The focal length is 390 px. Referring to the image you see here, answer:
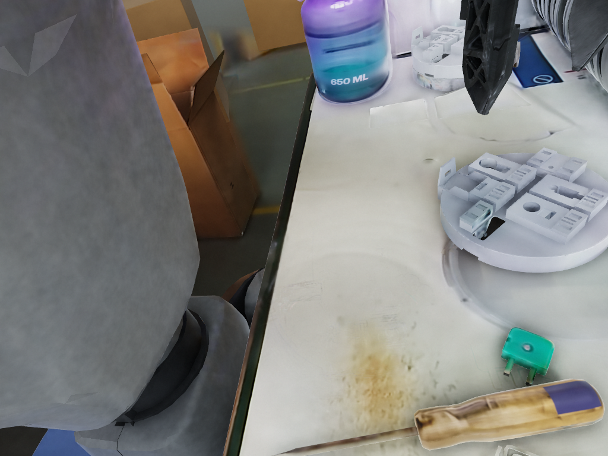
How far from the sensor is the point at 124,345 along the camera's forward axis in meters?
0.191

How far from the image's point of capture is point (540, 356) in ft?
0.635

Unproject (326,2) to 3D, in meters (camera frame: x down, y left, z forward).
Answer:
(-0.218, -0.022, 0.380)

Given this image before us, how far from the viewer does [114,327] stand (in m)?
0.182

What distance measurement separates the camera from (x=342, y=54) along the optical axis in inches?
15.84

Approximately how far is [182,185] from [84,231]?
10.1 centimetres

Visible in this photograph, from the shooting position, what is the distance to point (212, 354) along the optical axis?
30.3 cm

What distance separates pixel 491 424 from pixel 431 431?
2.5 centimetres

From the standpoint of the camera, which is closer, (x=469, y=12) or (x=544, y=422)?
(x=544, y=422)

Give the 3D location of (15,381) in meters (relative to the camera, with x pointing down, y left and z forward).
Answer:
(0.056, 0.105, 0.144)

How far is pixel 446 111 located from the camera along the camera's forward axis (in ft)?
1.269

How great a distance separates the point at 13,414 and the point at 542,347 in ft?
0.769

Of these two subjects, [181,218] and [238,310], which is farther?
[238,310]

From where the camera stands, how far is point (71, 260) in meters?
0.154

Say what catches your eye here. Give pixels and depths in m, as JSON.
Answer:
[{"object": "grey round housing", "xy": [560, 217], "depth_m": 0.236}, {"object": "screwdriver", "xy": [499, 417], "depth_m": 0.171}, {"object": "green plug", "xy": [530, 354], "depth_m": 0.195}, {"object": "purple water bottle", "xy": [339, 42], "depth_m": 0.394}]

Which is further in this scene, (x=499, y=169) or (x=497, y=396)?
(x=499, y=169)

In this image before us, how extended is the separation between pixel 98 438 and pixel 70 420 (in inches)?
4.81

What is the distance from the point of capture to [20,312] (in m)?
0.138
